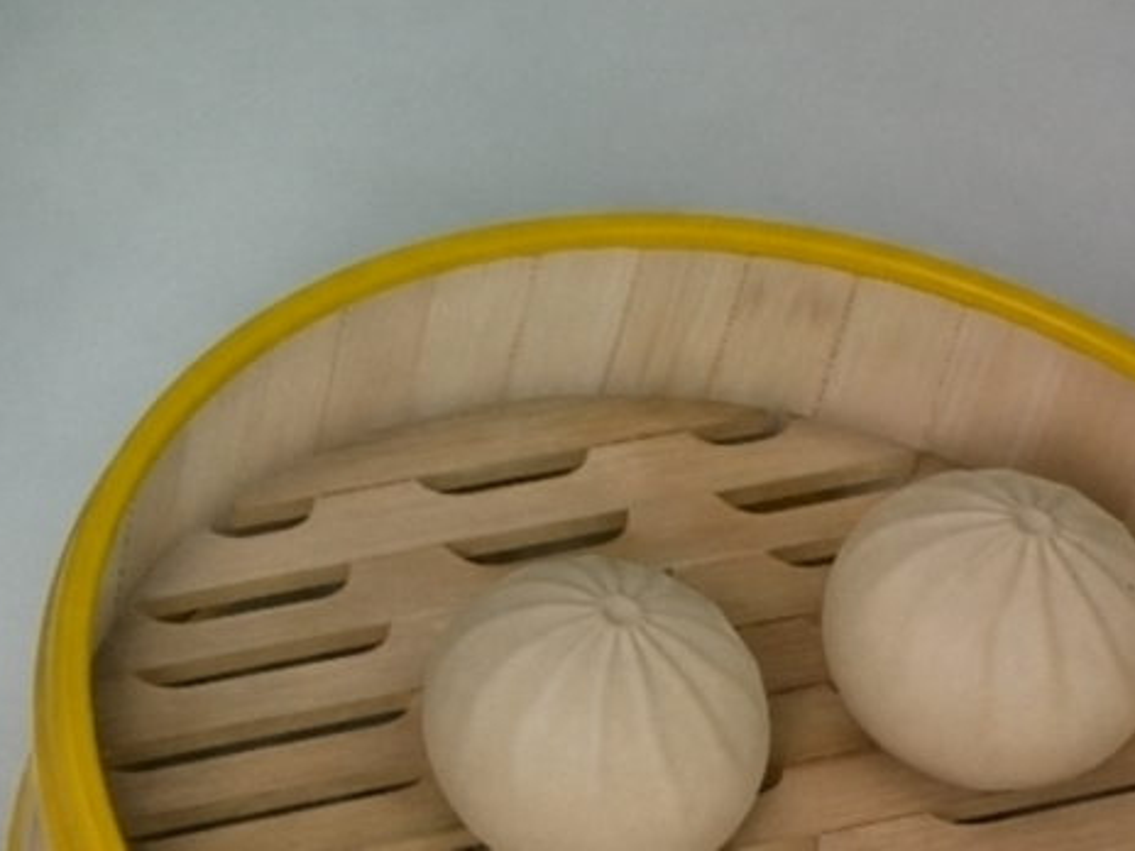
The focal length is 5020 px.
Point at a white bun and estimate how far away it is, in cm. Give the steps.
Pixel: (617, 656)
Opposite edges: (423, 703), (765, 703)
Span in pixels = 765 − 423 = 342 px
Physical span ≈ 5.0 cm
Depth = focal length × physical span / span in pixels = 5020 × 5.0 / 342 = 73.4 cm
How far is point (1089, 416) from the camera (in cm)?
80.1
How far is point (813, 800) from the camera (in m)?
0.763
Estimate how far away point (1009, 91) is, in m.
0.935
